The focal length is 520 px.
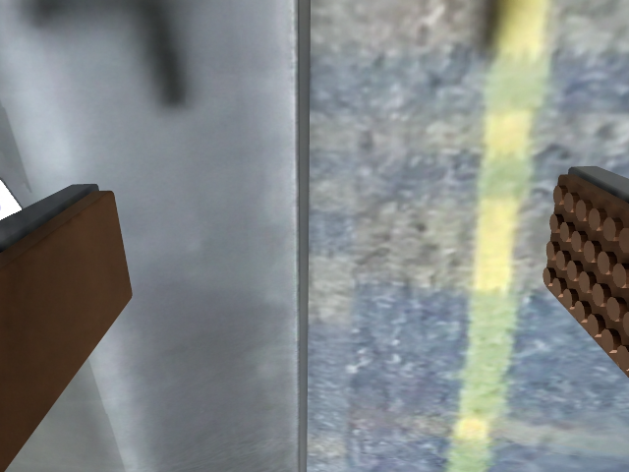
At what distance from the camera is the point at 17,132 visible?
0.413 feet

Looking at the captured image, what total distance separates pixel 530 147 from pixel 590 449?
6.06 inches

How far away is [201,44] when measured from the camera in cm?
12.8

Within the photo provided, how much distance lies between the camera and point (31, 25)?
0.113 metres

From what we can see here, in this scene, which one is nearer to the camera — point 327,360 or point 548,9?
point 548,9

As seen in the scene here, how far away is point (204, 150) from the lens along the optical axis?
0.470 feet

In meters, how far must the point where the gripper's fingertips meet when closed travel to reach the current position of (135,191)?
0.069

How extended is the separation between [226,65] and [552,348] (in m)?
0.161

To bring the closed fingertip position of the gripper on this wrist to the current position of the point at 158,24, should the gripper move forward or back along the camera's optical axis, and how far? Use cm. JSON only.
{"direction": "forward", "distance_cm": 2.3}

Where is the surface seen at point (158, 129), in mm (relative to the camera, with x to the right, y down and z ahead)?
(-41, -28, 135)

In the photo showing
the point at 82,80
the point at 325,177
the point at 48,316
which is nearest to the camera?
the point at 48,316

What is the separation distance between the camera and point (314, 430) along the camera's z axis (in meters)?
0.253

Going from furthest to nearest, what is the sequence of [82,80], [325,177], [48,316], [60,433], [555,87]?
[60,433] → [325,177] → [555,87] → [82,80] → [48,316]

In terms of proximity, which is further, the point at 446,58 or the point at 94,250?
the point at 446,58

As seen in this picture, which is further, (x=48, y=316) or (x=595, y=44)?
(x=595, y=44)

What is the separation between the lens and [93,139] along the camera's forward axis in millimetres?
131

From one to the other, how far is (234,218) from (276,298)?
36 millimetres

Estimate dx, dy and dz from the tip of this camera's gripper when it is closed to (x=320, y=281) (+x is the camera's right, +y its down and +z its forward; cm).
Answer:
(-0.1, 2.1, 10.1)

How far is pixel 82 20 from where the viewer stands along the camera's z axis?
11.6 cm

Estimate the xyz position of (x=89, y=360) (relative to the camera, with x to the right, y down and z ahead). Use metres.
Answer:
(-0.074, 0.041, 0.171)

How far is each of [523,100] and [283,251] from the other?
0.086 metres

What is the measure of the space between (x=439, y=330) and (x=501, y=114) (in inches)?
3.54

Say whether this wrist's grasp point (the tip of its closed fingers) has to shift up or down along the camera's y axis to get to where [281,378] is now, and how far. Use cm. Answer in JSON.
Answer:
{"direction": "down", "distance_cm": 5.9}

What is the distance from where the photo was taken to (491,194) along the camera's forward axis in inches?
6.65

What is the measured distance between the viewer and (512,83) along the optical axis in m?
0.149

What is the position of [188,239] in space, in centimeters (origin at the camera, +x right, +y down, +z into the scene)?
(-3.8, 0.1, 15.7)

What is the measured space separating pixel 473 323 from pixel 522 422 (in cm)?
6.3
